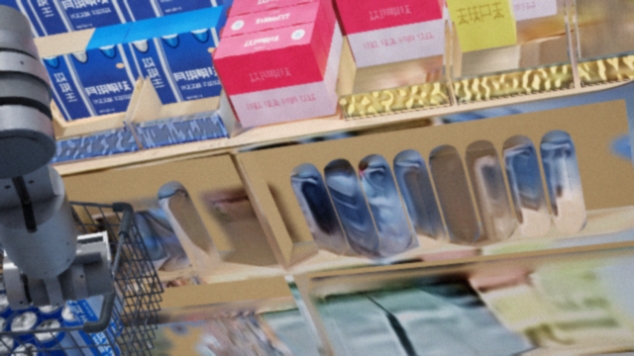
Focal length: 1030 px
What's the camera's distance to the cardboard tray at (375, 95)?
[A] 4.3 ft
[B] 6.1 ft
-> B
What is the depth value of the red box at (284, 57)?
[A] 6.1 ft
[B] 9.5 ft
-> A
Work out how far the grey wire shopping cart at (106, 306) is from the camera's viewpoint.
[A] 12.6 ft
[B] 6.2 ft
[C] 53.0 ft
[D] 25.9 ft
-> B
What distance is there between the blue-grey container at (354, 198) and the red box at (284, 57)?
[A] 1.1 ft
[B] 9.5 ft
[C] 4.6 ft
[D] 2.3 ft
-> A
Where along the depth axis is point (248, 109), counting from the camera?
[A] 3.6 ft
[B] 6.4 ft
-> B
